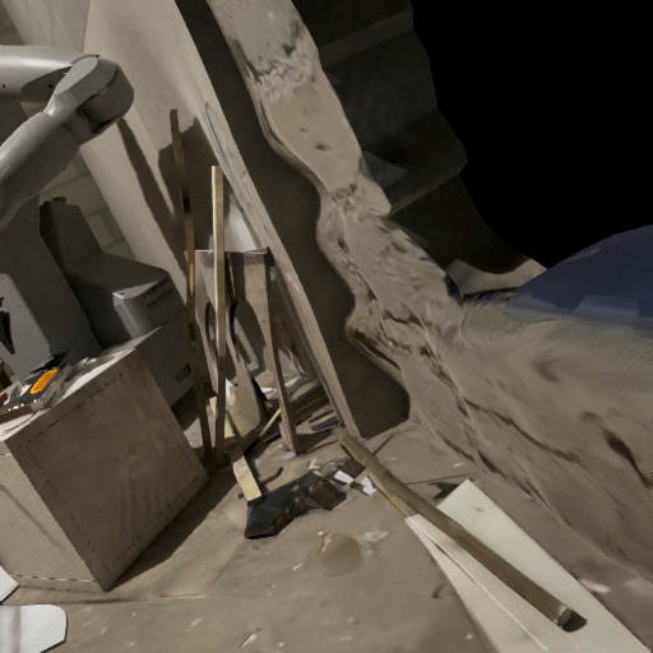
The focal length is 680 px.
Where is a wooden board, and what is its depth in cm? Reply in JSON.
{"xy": [248, 267], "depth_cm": 134.0}
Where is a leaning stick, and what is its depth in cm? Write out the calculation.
Position in the image: (220, 412)
Endpoints: (218, 166), (220, 466)
Size in the image = √((220 − 218)² + (466 − 166)²) = 300 px
True size ≈ 61.1 cm
Distance from the camera = focal length × true size ÷ size in the image = 680 × 61.1 ÷ 300 = 138.5 cm
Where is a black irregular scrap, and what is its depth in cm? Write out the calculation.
Position in the image: (288, 505)
Endpoints: (245, 528), (331, 482)
Size in the image = √((331 − 245)² + (528 − 482)²) = 98 px
True size ≈ 16.3 cm
Distance from the camera = focal length × true size ÷ size in the image = 680 × 16.3 ÷ 98 = 113.1 cm
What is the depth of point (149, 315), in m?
1.808
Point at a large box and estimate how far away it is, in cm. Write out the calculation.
Position in the image: (88, 495)
Endpoints: (34, 415), (144, 548)
Size in the image = √((144 − 34)² + (548 − 415)²) = 173 px
True size ≈ 31.3 cm
Distance from the camera = focal length × true size ÷ size in the image = 680 × 31.3 ÷ 173 = 123.0 cm
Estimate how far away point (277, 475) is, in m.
1.266
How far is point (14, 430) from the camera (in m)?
1.100
